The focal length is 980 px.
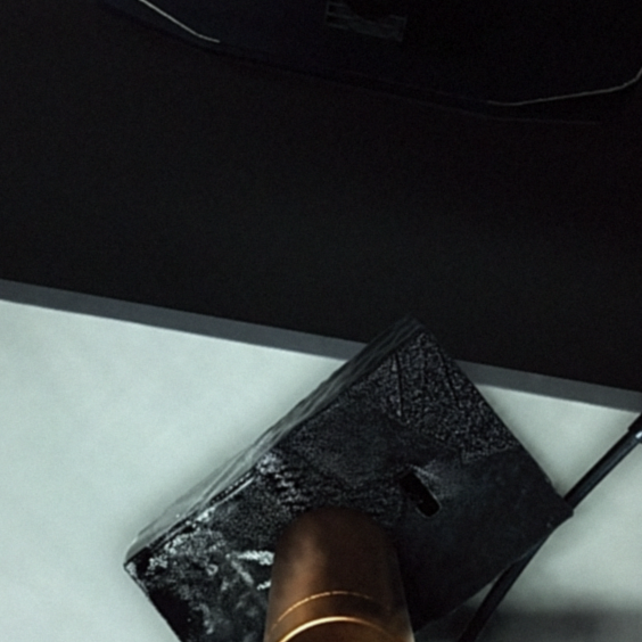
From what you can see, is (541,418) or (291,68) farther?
(291,68)

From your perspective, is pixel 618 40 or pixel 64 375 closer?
pixel 64 375

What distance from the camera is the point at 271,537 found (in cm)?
26.2

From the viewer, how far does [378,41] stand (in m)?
0.840

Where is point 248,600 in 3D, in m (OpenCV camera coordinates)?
(-0.019, 0.075, 0.265)

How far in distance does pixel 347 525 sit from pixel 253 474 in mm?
30

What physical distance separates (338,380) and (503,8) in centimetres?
67.1

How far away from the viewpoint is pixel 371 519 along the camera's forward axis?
0.850 ft

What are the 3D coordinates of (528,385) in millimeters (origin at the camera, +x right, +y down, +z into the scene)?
(63, 19, 298)

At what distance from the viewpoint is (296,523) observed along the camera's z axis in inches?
10.15

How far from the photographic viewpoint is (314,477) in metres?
0.259

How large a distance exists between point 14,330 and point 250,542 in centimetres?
9.3

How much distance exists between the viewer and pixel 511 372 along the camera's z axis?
315 mm

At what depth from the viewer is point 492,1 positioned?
85.5cm

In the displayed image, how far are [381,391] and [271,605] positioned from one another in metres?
0.062

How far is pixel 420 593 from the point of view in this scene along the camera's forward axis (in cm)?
26.6

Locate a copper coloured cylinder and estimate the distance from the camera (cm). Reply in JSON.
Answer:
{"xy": [344, 533], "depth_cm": 24.2}

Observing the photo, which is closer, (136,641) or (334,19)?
(136,641)
